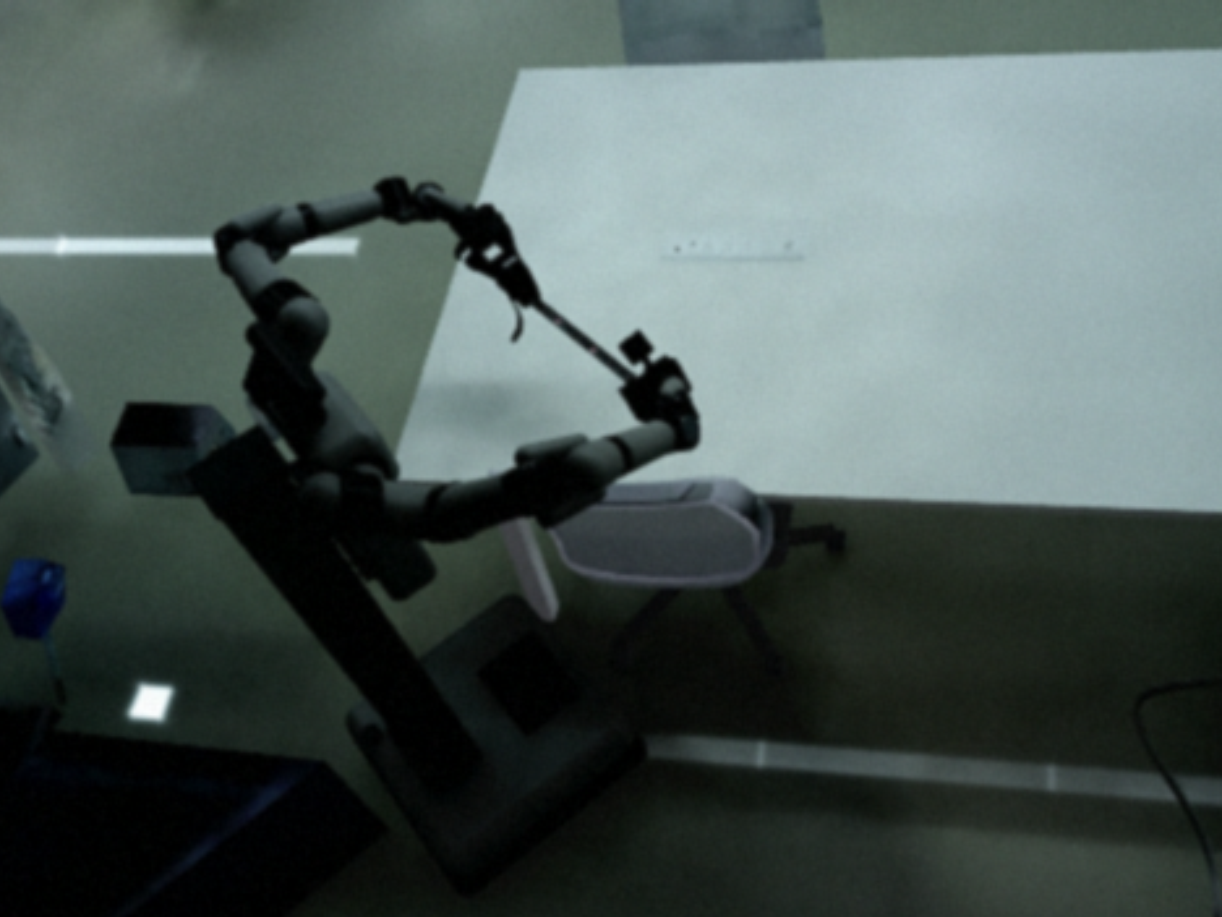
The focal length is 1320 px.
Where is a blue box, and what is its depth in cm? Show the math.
Position in the image: (37, 604)
Edge pixels: (21, 637), (46, 559)
Span in pixels = √((46 - 21)² + (637 - 559)²) = 82 px
True span ≈ 15.2 cm
Distance = focal length · true span / span in pixels = 1320 · 15.2 / 82 = 244.7 cm
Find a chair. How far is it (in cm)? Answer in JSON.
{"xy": [664, 552], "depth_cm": 250.3}
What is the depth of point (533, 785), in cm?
268.7
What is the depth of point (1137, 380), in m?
2.386
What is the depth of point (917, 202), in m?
2.721
